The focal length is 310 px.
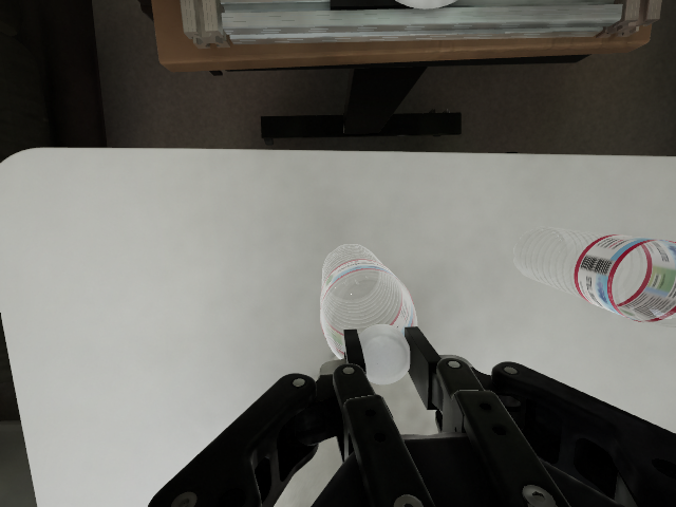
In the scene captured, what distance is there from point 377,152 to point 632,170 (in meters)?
0.294

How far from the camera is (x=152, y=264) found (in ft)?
1.185

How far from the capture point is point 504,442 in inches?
2.91

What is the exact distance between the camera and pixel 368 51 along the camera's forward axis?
362 mm

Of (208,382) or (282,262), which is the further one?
(208,382)

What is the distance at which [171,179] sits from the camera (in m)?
0.345

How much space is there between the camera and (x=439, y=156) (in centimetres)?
34.7

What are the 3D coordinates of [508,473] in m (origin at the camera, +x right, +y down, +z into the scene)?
(0.036, 0.047, 0.066)

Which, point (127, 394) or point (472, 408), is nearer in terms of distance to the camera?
point (472, 408)

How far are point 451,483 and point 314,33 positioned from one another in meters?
0.410

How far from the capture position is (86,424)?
1.295 feet

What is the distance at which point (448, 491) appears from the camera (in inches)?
2.70

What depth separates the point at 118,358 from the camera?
1.248ft

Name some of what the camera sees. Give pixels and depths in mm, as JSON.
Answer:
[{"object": "water bottle", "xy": [615, 261], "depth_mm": 234}]

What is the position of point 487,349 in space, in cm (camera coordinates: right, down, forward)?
(18.8, 12.0, 38.8)

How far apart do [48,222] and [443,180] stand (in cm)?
45.1

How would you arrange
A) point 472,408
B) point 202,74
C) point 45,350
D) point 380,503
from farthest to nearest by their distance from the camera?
point 202,74 > point 45,350 > point 472,408 > point 380,503

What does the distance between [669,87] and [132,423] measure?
171.7 centimetres
